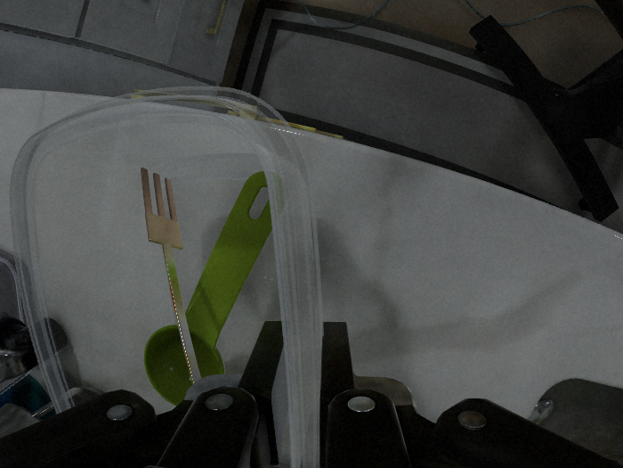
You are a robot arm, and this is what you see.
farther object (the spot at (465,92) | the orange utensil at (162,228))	The spot at (465,92).
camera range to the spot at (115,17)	545 millimetres.
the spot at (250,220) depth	151 millimetres.
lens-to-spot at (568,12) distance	845 millimetres.
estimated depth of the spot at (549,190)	960 millimetres.
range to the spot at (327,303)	196 millimetres.
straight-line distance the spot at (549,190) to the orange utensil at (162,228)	1113 millimetres.
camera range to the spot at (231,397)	62 millimetres.
